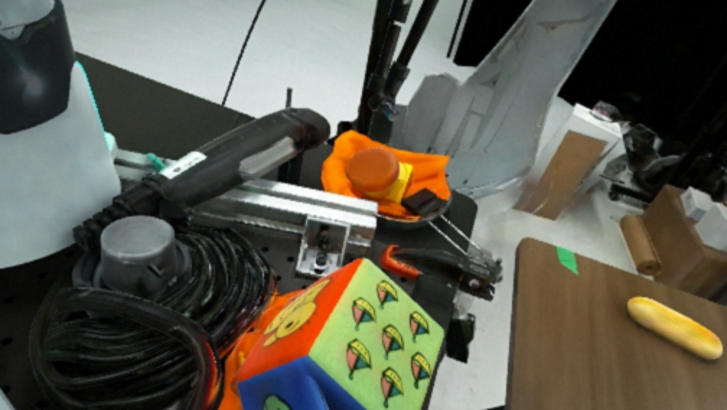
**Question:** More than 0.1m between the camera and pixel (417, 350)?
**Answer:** Yes.

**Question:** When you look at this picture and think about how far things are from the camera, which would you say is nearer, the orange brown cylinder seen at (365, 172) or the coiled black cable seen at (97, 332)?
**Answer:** The coiled black cable is nearer.

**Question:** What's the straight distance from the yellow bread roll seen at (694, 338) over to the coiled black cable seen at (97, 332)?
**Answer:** I get 0.542m.

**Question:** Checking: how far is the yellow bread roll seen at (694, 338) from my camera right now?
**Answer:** I'd estimate 0.452m.

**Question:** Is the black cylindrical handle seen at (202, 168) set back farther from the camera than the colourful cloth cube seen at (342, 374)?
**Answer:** Yes.

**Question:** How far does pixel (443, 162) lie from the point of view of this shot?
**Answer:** 0.544m or so.

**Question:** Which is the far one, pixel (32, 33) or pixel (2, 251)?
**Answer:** Pixel (2, 251) is the farther one.

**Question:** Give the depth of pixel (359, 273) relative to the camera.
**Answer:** Looks like 0.266m.

